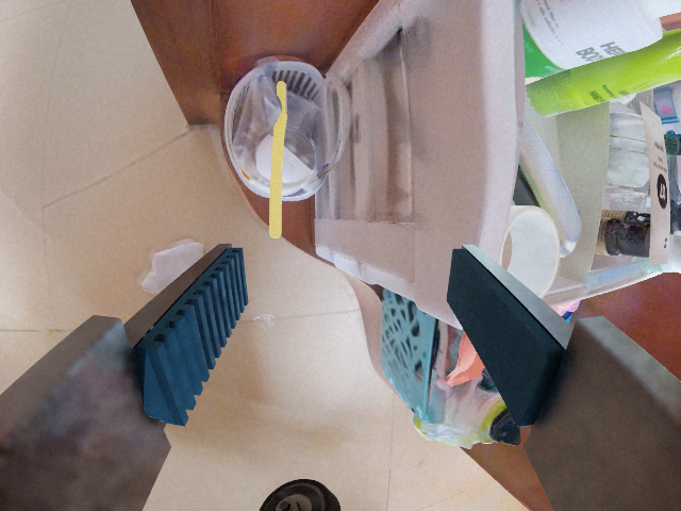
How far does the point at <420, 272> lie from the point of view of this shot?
The point at <420, 272> sits about 6.1 inches away.
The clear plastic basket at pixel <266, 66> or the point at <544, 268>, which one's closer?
That would be the point at <544, 268>.
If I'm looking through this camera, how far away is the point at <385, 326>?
Somewhere near 15.7 inches.
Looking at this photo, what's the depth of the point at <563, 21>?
The depth is 3.0 inches.
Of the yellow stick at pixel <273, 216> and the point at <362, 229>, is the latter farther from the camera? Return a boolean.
false
